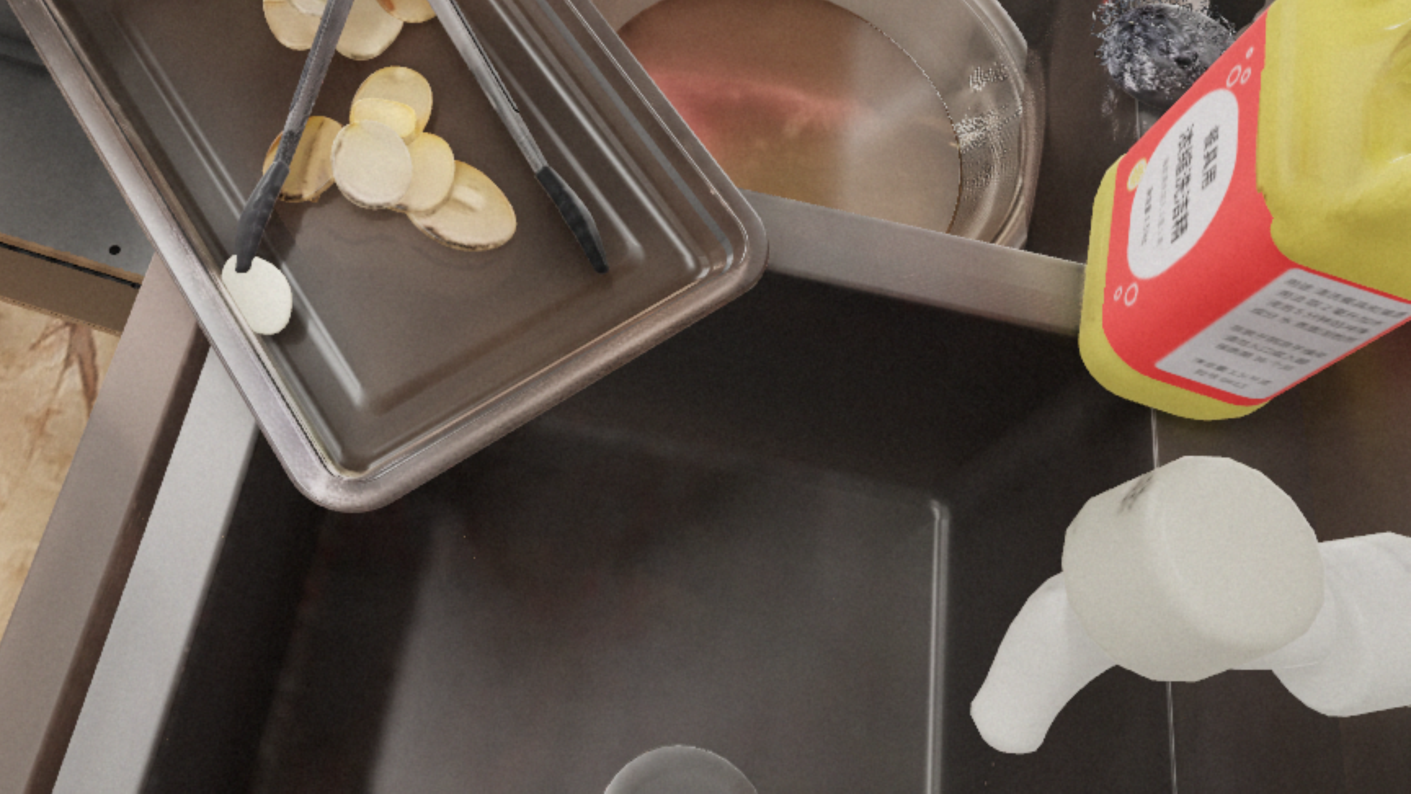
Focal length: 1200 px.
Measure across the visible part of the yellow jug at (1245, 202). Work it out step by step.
Real size ≈ 17.5 cm
Opposite edges: (1245, 31), (1245, 414)
Apparent size = 414 − 31 = 383 px
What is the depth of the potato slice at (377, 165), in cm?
57.0
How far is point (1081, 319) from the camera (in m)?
0.601
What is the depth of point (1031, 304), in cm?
61.5
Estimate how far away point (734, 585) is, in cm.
78.2
